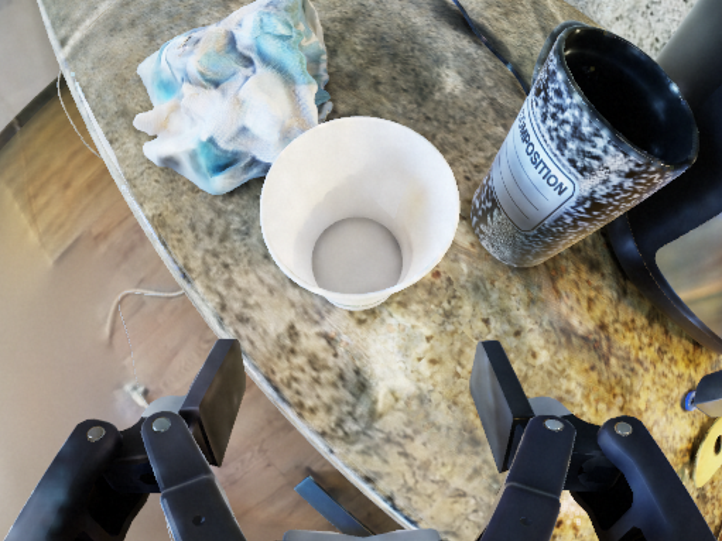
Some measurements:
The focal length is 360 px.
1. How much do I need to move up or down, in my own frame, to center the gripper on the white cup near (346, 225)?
Up 0.2 cm
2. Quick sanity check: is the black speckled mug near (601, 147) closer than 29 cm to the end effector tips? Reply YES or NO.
YES
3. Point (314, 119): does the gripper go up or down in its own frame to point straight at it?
Up
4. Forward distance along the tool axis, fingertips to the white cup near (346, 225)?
14.2 cm
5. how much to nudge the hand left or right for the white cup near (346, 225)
Left 0.6 cm
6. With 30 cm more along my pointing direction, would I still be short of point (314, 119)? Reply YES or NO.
NO
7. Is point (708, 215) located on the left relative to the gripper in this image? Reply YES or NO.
NO
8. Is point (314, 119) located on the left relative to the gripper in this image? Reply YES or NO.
YES
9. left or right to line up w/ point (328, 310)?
Left
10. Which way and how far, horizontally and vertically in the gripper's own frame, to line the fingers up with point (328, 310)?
Left 1.9 cm, down 4.8 cm
